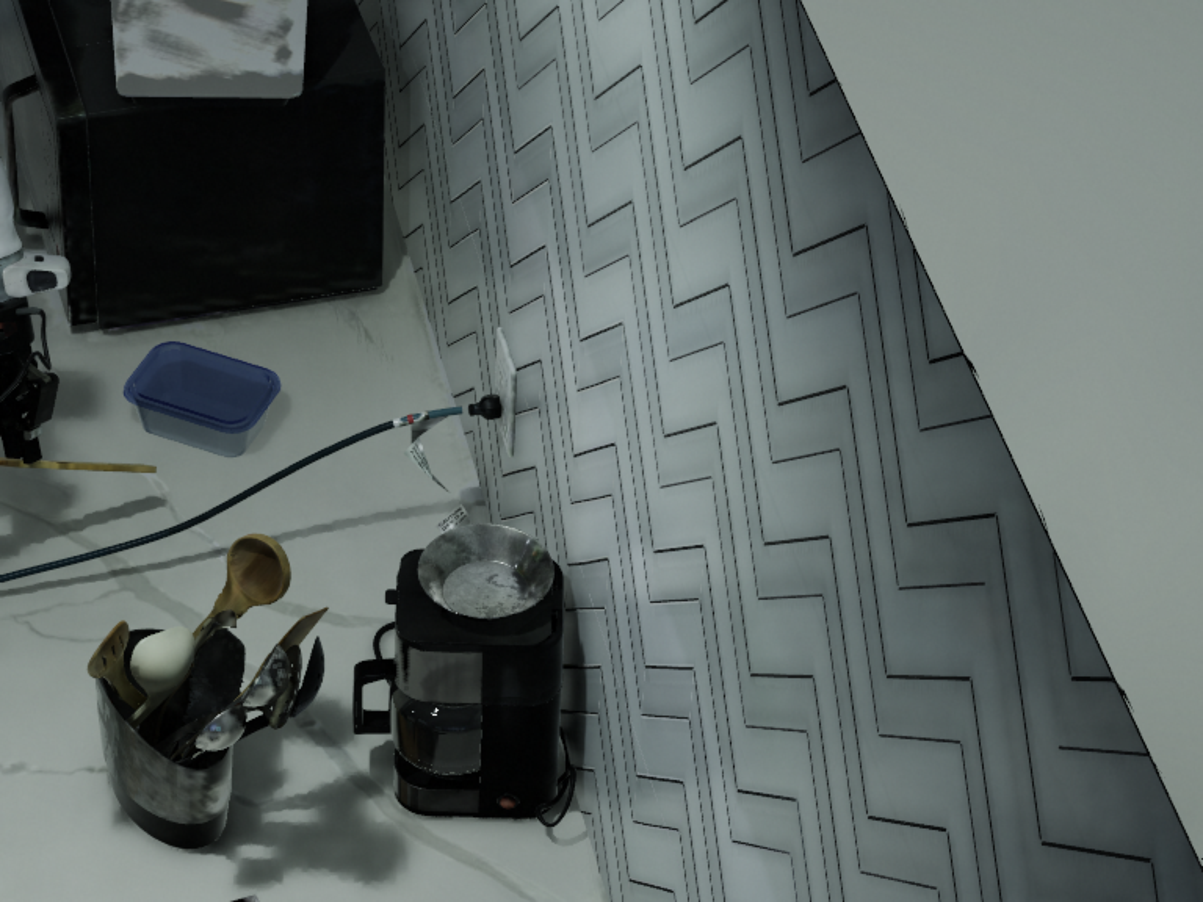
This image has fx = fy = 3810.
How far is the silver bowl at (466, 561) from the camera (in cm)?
378.2
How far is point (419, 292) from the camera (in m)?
4.568
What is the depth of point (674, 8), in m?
3.114
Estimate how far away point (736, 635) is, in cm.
316.5
